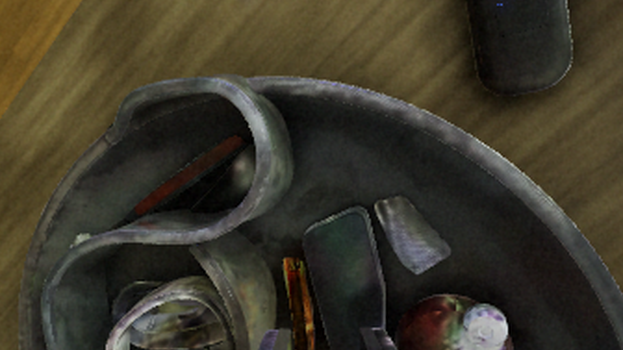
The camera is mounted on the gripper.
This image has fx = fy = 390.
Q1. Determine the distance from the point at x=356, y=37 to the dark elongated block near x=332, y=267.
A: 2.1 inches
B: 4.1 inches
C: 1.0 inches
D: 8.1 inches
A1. B

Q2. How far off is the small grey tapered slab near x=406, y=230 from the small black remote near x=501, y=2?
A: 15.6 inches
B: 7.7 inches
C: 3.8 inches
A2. C

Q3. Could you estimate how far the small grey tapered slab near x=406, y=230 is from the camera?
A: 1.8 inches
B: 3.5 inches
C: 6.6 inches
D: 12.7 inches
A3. C

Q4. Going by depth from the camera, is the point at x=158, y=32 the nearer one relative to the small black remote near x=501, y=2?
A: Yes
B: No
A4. B

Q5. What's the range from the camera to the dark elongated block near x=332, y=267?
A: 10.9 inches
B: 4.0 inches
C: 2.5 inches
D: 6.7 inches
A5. D

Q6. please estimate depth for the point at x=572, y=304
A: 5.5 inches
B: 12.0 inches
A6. A

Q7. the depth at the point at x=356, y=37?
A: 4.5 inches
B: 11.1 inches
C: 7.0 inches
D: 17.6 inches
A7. C

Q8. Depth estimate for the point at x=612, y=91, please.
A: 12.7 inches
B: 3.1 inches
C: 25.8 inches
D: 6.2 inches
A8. D

